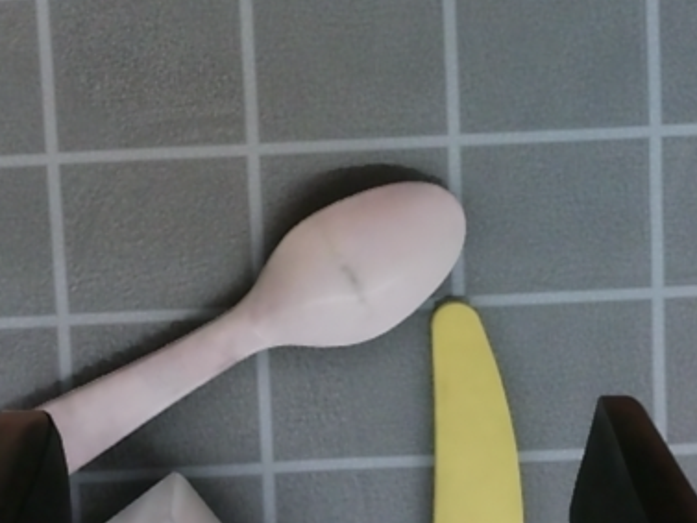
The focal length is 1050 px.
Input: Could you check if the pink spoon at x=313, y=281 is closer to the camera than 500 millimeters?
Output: Yes.
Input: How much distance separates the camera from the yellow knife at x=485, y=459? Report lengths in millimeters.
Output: About 259 millimeters.
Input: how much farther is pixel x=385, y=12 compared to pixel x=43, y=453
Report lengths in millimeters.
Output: About 142 millimeters.
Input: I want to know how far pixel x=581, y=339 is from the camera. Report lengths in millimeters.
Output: About 261 millimeters.
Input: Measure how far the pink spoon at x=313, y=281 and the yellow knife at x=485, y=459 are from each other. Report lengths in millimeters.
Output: About 61 millimeters.
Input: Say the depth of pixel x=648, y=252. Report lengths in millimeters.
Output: About 259 millimeters.
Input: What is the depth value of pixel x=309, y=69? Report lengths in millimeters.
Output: About 247 millimeters.
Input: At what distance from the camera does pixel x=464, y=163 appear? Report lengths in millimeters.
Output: About 253 millimeters.
